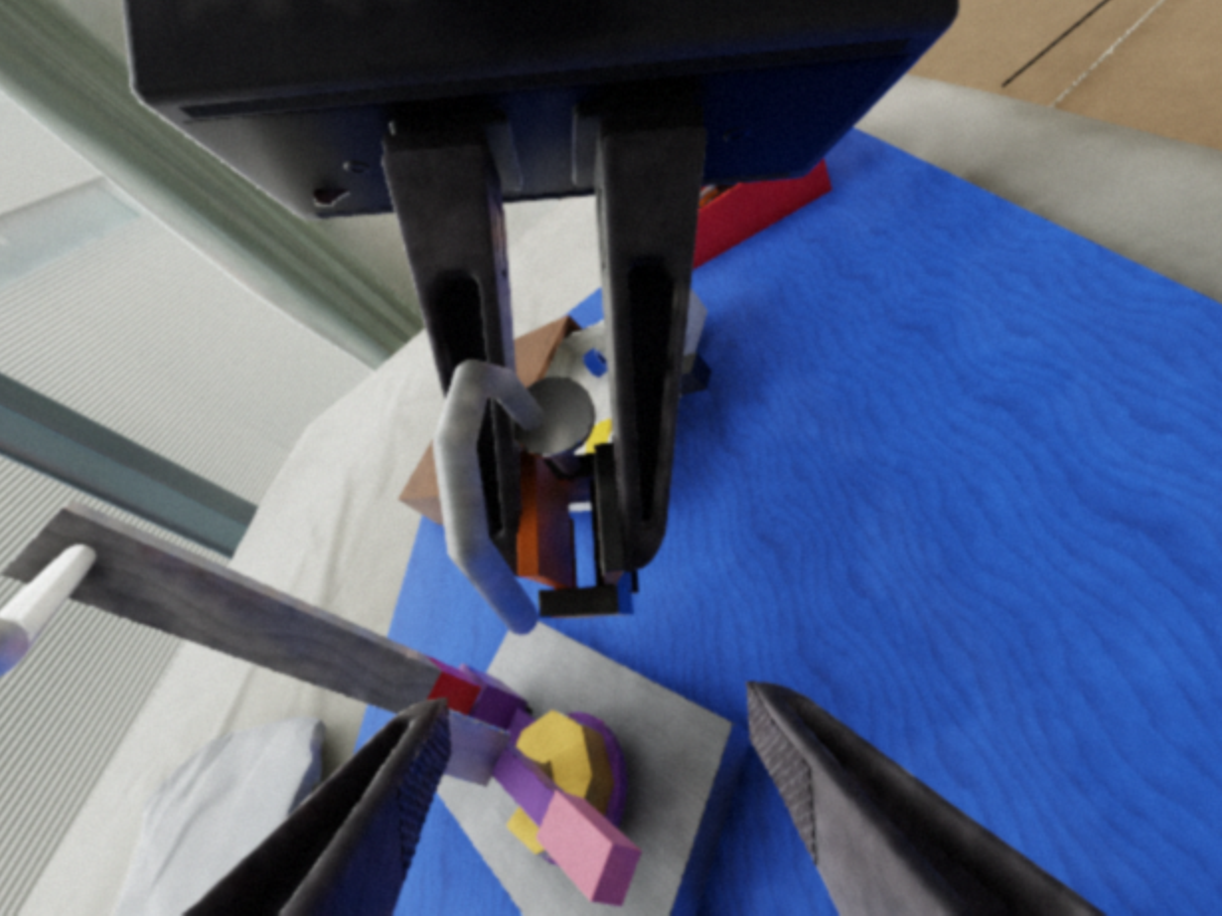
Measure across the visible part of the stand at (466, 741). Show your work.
True size: about 24.0 cm
Edges: (14, 559), (717, 843)
Size in the image = sqrt((717 - 14)^2 + (843 - 559)^2) = 758 px
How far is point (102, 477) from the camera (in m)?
1.165
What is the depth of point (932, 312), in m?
0.250
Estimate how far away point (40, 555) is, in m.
0.145
